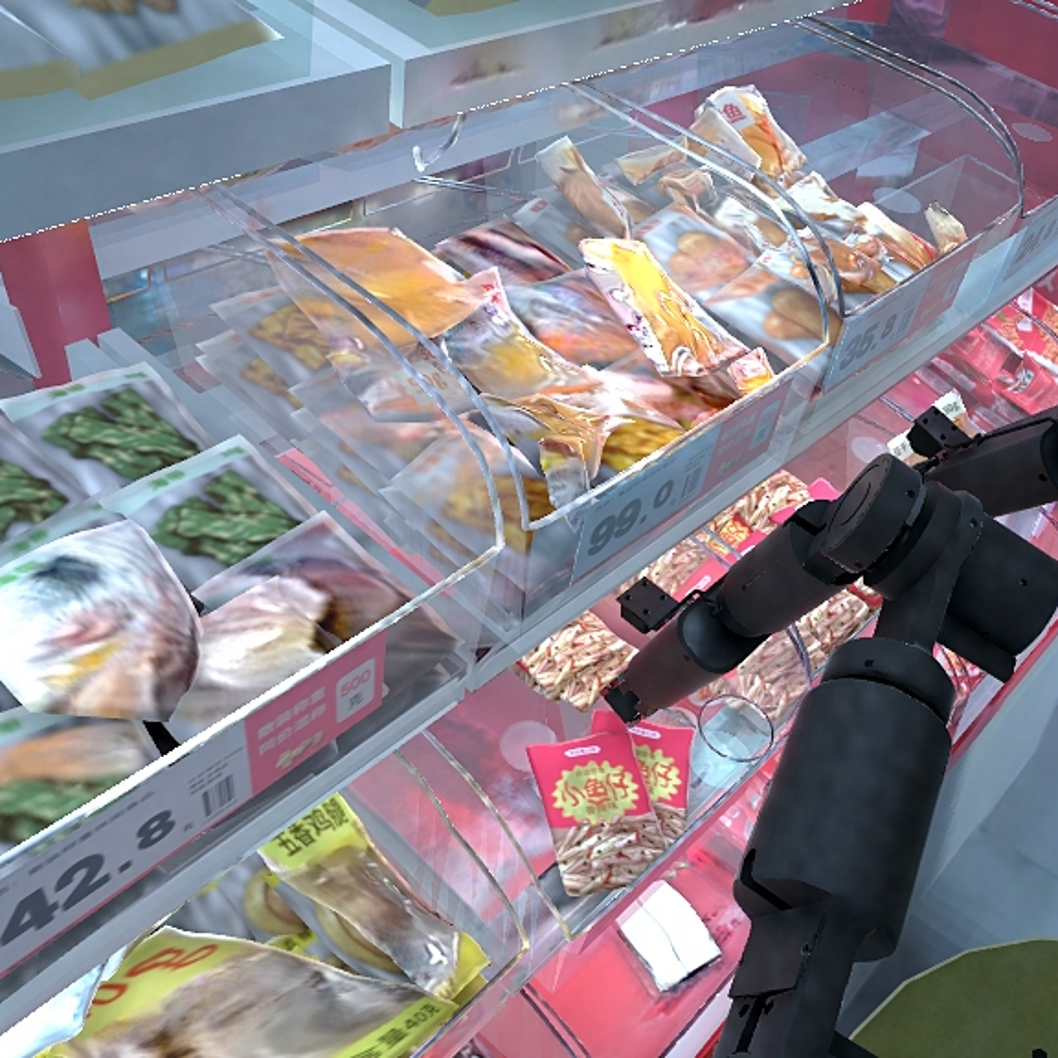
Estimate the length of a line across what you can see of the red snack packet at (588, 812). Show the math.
Actual size: about 7.5 cm
Edges: (547, 824), (649, 795)
Size in pixels = sqrt((649 - 547)^2 + (824 - 795)^2) = 106 px
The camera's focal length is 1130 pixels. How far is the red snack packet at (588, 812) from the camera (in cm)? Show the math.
Distance = focal length * actual size / size in pixels = 1130 * 7.5 / 106 = 80.0 cm
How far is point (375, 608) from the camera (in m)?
0.504
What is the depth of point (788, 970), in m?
0.400
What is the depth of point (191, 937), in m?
0.611
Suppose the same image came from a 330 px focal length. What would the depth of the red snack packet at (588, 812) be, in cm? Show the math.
Distance = focal length * actual size / size in pixels = 330 * 7.5 / 106 = 23.3 cm
